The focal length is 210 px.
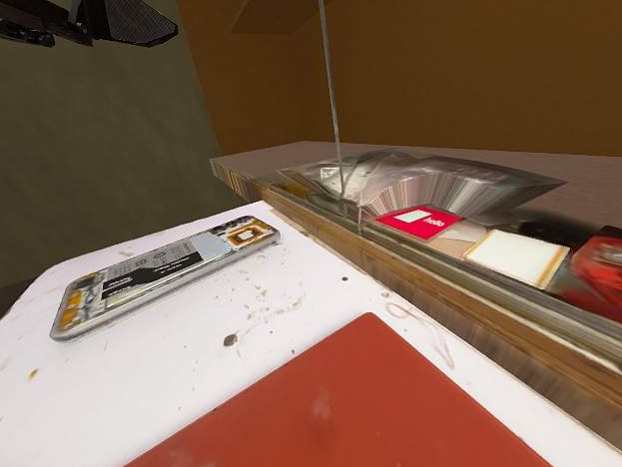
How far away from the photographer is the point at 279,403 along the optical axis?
9.0 cm

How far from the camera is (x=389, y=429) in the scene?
7.9 cm

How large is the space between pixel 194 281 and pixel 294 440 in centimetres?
13.0

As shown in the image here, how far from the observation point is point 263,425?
85 mm

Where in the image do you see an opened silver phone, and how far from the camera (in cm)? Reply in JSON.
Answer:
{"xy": [121, 293], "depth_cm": 15.7}

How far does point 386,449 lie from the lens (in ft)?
0.24

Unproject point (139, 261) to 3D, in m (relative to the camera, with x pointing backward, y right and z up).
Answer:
(-0.193, -0.154, -0.025)

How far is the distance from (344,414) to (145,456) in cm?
7.6

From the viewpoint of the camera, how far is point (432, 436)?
2.99 inches

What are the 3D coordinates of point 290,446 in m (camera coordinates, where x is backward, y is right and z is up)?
(-0.078, -0.008, -0.076)

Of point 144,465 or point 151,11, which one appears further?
point 151,11

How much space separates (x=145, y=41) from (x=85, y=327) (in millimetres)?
215

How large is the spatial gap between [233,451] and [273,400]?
20 millimetres

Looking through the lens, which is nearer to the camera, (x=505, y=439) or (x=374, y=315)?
(x=505, y=439)

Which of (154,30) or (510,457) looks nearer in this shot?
(510,457)

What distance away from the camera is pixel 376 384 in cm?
9.2

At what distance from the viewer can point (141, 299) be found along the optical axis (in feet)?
0.49

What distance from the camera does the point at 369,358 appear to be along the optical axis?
0.10 metres
